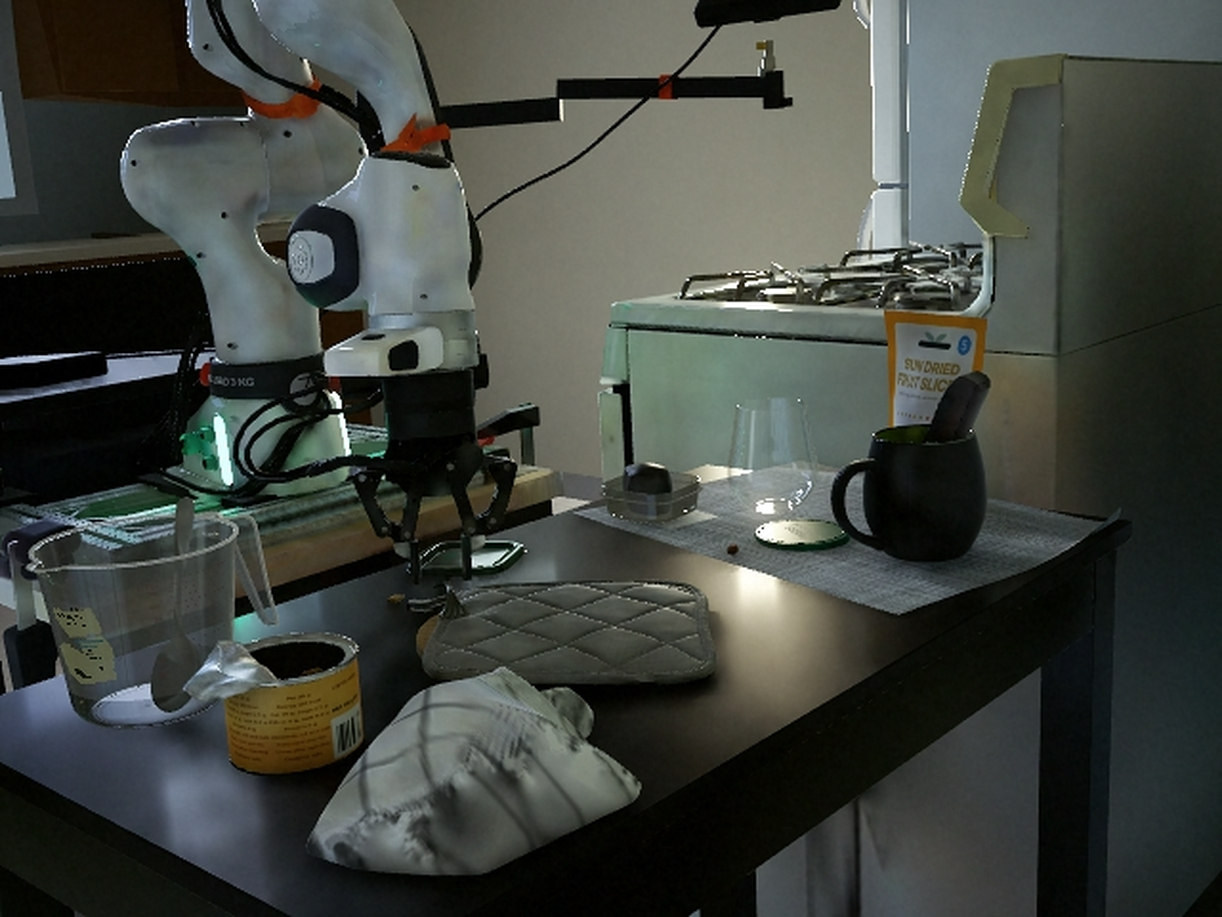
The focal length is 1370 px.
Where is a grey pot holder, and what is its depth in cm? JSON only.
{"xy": [594, 631], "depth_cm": 101.4}
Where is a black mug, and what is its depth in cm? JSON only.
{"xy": [921, 503], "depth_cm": 114.9}
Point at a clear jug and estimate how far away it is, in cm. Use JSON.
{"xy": [102, 591], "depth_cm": 87.9}
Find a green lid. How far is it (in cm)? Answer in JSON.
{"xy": [827, 533], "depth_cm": 126.3}
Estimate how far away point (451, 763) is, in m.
0.73
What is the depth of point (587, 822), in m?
0.75
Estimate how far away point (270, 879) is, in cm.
71.4
